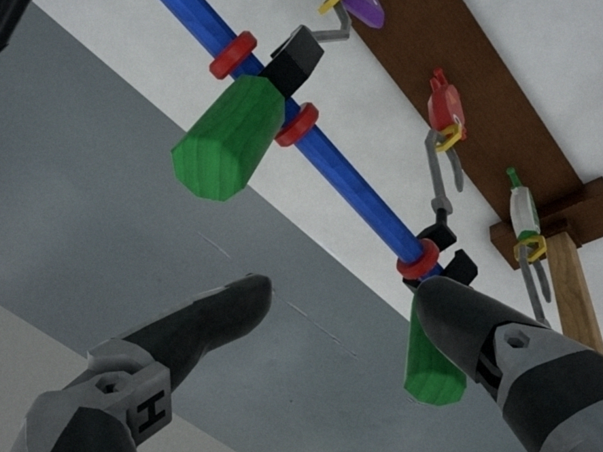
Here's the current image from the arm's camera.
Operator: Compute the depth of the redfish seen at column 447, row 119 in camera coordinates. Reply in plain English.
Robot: The camera is 240 millimeters from the redfish seen at column 447, row 119.
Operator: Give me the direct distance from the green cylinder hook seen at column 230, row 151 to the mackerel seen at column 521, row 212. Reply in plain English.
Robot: Roughly 231 millimeters in a straight line.
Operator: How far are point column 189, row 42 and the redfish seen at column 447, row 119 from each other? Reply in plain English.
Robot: It's about 196 millimeters.
